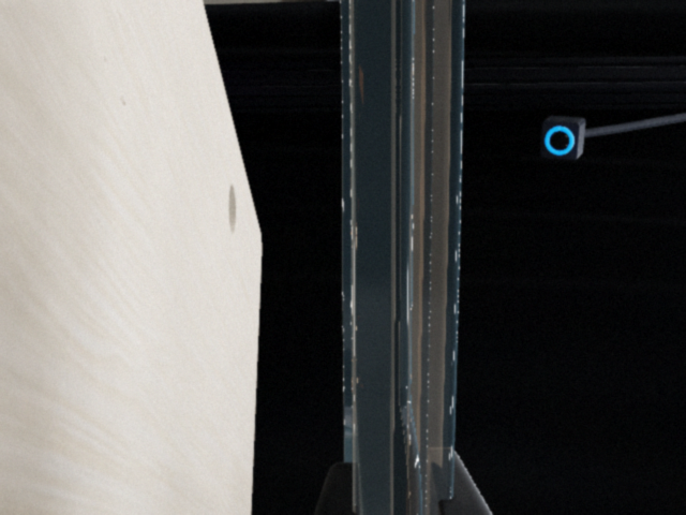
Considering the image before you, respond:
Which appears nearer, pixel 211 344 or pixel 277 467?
pixel 211 344

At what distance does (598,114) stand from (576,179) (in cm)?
19.1

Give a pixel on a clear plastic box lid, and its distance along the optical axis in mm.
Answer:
[421,189], 78 mm

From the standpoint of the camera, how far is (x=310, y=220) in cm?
180.5

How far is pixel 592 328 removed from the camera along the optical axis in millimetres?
1703

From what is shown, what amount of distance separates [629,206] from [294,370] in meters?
0.835

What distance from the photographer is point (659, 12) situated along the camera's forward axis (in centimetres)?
171.4

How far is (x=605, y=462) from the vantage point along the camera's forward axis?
162.4cm

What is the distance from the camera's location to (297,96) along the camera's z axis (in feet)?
5.696

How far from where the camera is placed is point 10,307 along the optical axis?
277 mm

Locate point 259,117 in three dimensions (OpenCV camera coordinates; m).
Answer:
(-0.204, -0.343, 1.988)

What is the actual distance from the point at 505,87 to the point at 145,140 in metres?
1.355

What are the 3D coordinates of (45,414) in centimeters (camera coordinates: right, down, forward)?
(-11.3, 6.0, 30.9)

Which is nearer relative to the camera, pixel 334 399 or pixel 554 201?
pixel 334 399

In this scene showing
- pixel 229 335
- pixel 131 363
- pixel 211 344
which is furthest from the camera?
pixel 229 335

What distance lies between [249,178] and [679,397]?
103.7 centimetres

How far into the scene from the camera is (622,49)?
5.955 ft

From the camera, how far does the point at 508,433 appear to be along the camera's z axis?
165.7cm
